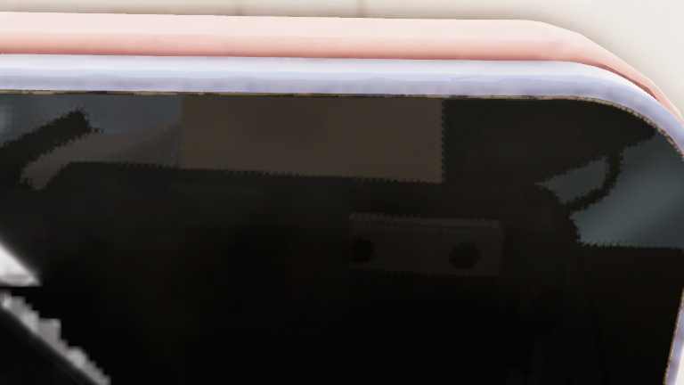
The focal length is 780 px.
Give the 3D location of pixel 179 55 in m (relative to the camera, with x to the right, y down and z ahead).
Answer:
(-0.012, -0.010, 0.058)

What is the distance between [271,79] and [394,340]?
0.075 ft

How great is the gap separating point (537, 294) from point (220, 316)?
2.5 cm

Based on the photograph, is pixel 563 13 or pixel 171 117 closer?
pixel 171 117

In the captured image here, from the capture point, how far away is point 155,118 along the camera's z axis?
5.4cm

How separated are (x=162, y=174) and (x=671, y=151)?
0.120 feet

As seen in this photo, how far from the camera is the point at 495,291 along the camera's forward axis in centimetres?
6.0

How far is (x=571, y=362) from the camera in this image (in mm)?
63

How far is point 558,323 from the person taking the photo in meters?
0.061

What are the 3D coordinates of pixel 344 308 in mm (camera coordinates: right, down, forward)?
(0, 9, 61)

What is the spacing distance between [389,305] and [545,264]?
1.2 centimetres

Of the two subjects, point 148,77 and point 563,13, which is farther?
point 563,13

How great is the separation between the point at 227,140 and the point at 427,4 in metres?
0.029

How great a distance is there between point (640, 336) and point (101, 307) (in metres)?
0.042

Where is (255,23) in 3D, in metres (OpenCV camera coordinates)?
(-0.007, -0.014, 0.063)

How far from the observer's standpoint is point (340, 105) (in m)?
0.054

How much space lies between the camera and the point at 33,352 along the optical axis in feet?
0.202

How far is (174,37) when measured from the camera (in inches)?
2.29

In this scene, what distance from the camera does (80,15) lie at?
0.065 metres

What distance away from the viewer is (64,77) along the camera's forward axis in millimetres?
54
